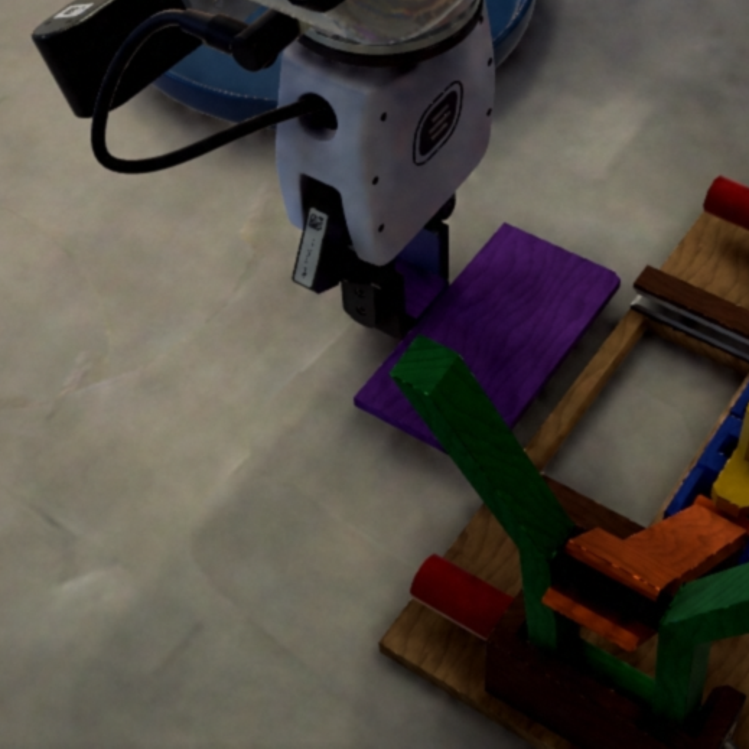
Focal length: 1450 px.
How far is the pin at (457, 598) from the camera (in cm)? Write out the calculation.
True span ~ 1.9 cm
Edges: (447, 617), (471, 574)
Span in the image = sqrt((471 - 447)**2 + (617 - 574)**2) = 49 px
Depth = focal length * true span / span in the image = 1450 * 1.9 / 49 = 56.2 cm
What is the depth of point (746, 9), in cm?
85.0
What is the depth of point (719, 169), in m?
0.760
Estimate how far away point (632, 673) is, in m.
0.529
